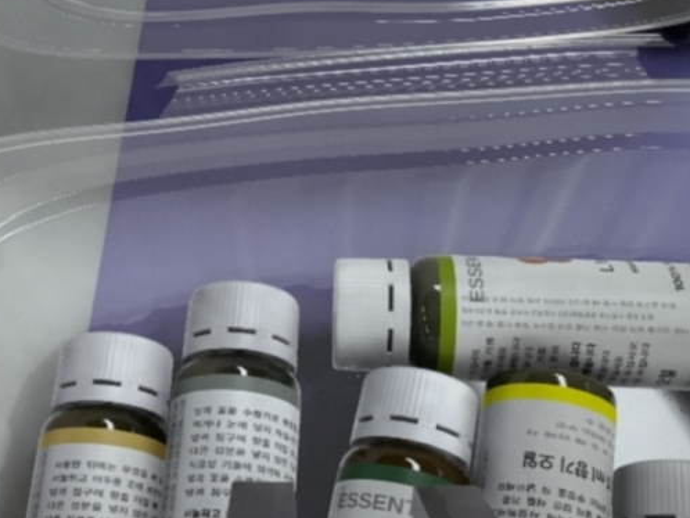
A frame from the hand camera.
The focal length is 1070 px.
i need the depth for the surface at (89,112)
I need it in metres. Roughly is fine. Approximately 0.25 metres
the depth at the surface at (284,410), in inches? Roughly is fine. Approximately 8 inches
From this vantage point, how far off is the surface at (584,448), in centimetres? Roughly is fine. Approximately 19 centimetres
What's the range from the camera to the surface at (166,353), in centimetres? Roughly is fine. Approximately 20 centimetres
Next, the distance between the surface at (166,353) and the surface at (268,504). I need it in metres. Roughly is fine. Approximately 0.09 metres
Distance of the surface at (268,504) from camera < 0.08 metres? No
